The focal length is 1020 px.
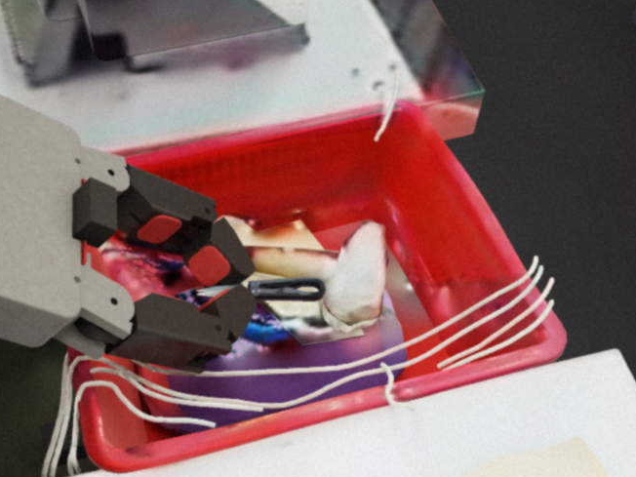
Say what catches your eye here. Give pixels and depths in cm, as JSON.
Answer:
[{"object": "white cord", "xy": [212, 374], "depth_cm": 82.9}, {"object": "black thread snips", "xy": [287, 290], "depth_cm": 85.3}]

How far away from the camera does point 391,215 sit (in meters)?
1.037

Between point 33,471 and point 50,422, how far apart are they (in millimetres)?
80

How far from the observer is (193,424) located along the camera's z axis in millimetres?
889

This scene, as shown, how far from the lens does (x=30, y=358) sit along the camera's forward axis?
1.638 m

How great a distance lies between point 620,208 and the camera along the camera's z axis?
1886 millimetres

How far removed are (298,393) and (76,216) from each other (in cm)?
28.2

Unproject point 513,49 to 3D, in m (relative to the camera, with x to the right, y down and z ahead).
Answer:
(0.409, -0.395, 2.116)

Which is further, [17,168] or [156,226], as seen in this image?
[156,226]

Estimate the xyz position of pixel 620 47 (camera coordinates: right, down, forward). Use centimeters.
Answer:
(64.1, -40.5, 213.9)

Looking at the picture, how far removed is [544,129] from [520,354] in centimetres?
124.3

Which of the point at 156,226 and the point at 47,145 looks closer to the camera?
the point at 47,145

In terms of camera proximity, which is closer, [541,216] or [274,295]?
[274,295]

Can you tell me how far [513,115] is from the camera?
6.583ft

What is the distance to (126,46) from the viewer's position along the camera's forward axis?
37.77 inches

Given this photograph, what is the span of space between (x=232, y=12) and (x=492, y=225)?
320mm

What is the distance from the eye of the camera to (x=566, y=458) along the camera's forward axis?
2.537 ft

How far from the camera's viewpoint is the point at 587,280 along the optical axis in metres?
1.787
